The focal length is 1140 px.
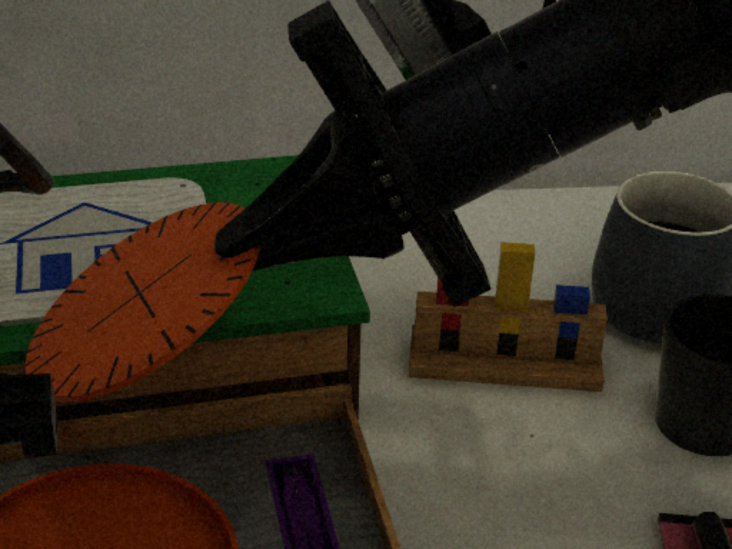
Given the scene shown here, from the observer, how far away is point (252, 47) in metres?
0.84

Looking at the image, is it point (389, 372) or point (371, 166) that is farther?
point (389, 372)

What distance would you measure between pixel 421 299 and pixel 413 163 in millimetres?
260

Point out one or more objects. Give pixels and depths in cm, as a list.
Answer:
- orange disc [165, 299]: 48.2 cm
- wooden block holder [536, 339]: 70.0 cm

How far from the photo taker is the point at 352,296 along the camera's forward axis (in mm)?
585

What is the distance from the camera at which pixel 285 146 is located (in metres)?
0.89

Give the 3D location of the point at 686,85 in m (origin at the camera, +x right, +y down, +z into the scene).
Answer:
(0.123, -0.073, 0.436)

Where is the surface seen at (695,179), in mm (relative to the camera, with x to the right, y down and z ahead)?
(218, -63, 751)

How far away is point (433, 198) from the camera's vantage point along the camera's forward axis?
45.5 cm

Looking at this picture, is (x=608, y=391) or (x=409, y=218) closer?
(x=409, y=218)

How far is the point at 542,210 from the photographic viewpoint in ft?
2.89

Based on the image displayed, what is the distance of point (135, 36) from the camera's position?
2.703ft

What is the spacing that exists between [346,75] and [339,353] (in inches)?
7.58

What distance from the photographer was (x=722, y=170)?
0.94 meters

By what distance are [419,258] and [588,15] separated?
15.78 inches

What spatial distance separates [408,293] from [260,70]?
208 mm

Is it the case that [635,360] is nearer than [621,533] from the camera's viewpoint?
No

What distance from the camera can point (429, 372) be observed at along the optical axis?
70.3 centimetres
